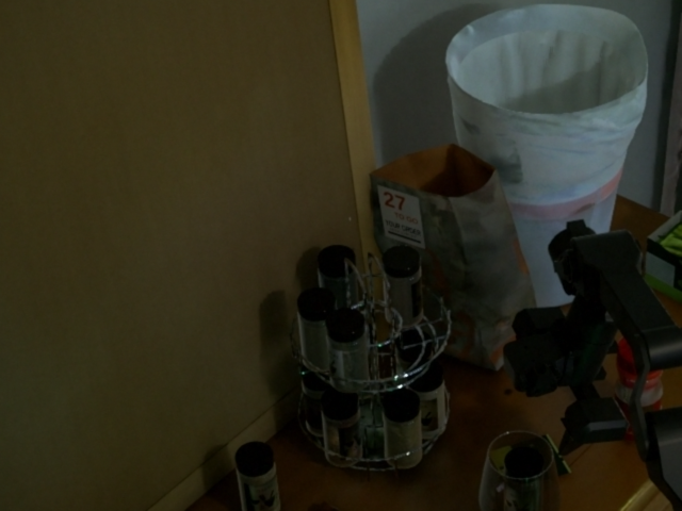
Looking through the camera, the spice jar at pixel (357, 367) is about 1.8 metres away.
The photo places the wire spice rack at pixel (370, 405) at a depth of 2.0 metres.
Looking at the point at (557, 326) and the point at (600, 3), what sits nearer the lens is the point at (557, 326).
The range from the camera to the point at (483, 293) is 2.0 metres.
